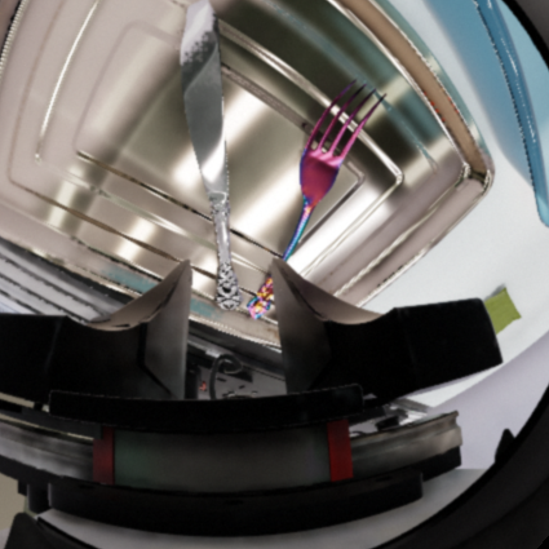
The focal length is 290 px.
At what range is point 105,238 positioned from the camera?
0.592ft

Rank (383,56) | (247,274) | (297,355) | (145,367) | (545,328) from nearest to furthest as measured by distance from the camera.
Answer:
(145,367)
(297,355)
(383,56)
(247,274)
(545,328)

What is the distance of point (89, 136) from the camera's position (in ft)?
0.418

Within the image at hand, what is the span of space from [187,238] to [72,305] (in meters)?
0.151

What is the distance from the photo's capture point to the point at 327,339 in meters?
0.068

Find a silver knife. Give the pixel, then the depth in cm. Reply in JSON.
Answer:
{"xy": [203, 44], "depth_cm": 10.6}

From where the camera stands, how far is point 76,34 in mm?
84

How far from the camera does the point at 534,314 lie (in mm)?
438

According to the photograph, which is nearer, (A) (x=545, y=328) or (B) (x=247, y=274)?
(B) (x=247, y=274)

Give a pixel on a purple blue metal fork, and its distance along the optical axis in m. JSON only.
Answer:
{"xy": [322, 172], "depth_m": 0.167}

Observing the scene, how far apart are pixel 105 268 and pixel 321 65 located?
200 mm

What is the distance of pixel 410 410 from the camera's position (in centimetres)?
70.2

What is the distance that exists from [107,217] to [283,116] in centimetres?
13.2

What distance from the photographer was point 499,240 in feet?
0.822

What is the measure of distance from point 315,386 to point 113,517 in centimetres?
7.4

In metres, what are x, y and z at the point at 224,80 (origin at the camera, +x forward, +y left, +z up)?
(0.124, 0.024, 0.101)

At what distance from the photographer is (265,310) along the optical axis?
0.838 ft

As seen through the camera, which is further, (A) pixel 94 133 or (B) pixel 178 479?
(A) pixel 94 133

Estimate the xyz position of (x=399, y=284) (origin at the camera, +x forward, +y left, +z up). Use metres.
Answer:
(0.269, -0.126, -0.011)
